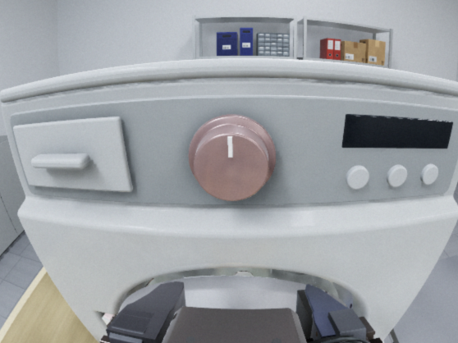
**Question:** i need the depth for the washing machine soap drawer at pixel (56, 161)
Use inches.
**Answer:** 5

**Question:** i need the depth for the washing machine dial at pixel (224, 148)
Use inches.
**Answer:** 5

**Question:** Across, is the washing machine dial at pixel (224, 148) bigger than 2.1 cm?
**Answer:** Yes.

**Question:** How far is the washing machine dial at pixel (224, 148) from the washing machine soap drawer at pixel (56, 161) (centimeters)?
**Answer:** 11

